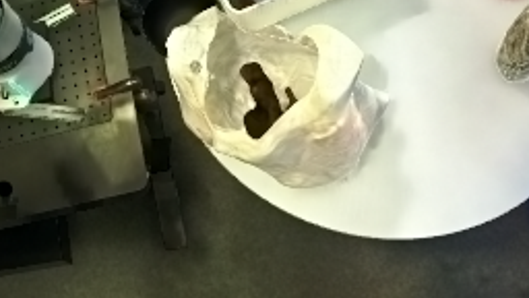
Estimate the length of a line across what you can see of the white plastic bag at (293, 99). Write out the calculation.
True size ≈ 40.1 cm
Endpoints: (169, 37), (369, 137)
Size in the image = √((369 − 169)² + (137 − 37)²) = 224 px
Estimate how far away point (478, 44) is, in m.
1.386
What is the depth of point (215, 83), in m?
1.331
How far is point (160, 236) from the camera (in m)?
2.047
